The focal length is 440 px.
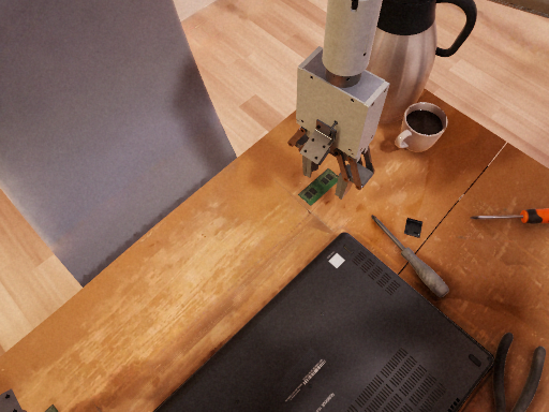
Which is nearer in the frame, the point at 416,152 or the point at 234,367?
the point at 234,367

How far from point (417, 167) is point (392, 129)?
0.083 m

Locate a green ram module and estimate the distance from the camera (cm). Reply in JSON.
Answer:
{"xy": [307, 194], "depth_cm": 68.3}

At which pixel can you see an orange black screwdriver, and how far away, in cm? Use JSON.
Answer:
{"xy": [535, 219], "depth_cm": 64.1}

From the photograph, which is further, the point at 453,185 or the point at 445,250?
the point at 453,185

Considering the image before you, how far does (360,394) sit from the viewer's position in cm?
52.5

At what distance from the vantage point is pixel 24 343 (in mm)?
585

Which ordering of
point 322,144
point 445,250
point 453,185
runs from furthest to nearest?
point 453,185, point 445,250, point 322,144

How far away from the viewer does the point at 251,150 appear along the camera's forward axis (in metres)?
0.727

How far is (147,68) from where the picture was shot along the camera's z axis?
0.747 metres

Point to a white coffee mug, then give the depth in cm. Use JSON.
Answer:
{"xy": [429, 121], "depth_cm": 69.2}

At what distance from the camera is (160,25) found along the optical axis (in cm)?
71.6

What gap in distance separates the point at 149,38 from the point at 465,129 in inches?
21.59

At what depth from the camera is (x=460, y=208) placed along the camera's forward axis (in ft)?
2.202

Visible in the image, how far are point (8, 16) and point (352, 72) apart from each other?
1.549ft

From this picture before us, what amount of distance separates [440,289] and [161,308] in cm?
38.0

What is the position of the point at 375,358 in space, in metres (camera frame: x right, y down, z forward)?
(0.125, 0.189, 0.544)

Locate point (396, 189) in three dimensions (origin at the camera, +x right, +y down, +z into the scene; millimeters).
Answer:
(191, -26, 689)

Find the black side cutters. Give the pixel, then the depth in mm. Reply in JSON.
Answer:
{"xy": [504, 339], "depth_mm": 565}

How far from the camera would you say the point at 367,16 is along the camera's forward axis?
1.215 ft

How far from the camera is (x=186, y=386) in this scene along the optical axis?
0.533 m
